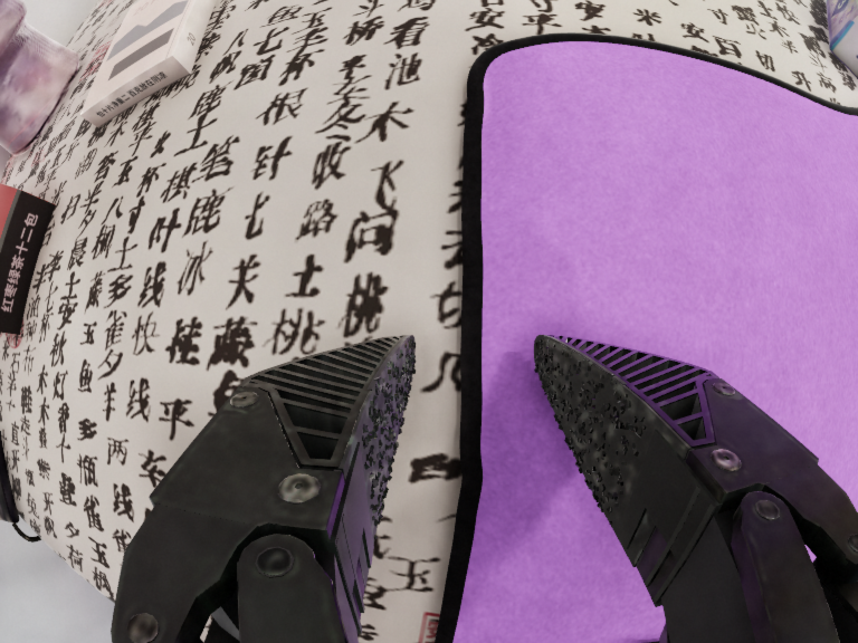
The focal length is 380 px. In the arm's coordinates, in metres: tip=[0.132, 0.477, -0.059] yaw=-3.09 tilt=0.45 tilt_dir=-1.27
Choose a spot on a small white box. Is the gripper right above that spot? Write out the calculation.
Small white box: pixel (158, 35)
Going straight down, the gripper lands at: (473, 355)
Error right in the image ≈ -0.187 m
Error up in the image ≈ 0.198 m
Image right, in the arm's axes = (cos(yaw), sin(yaw)) = (cos(-3.09), sin(-3.09)) = (-0.999, -0.052)
Image up, in the arm's axes = (-sin(yaw), cos(yaw)) = (0.052, -0.999)
Move = error right × image right + error up × image up = -0.187 × (-0.999, -0.052) + 0.198 × (0.052, -0.999) = (0.197, -0.188) m
Goal = tip + move = (0.132, 0.477) + (0.197, -0.188) = (0.329, 0.289) m
Length of the move = √(0.197² + (-0.188)²) = 0.272 m
Lined up (within 0.02 m)? 0.272 ≥ 0.02, so no
